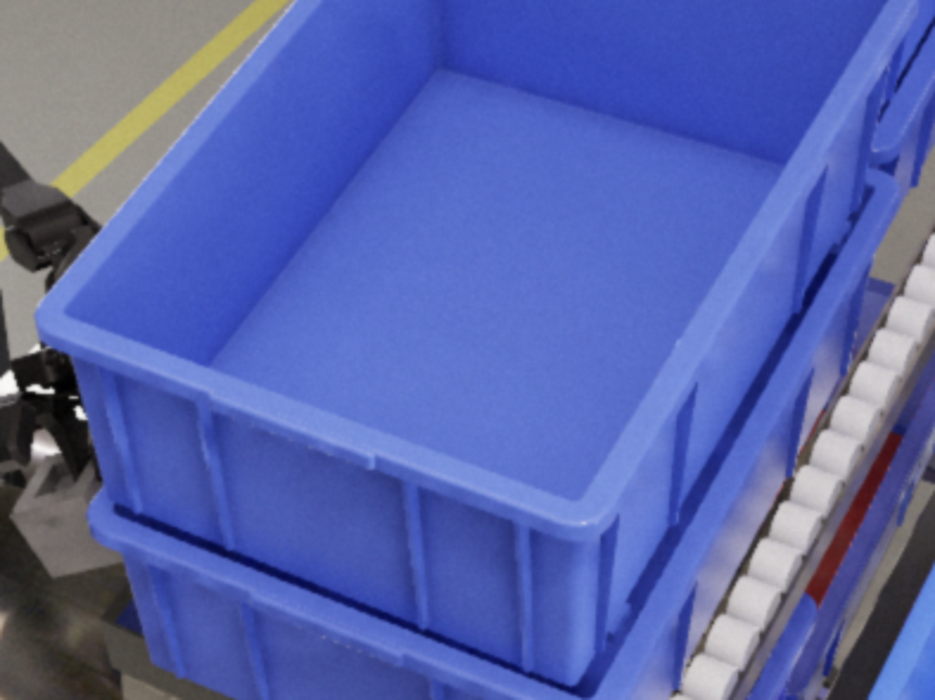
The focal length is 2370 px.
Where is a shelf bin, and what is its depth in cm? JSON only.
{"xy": [497, 354], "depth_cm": 153.5}
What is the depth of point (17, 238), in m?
2.257
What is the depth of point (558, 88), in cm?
168.8
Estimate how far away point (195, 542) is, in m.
1.614
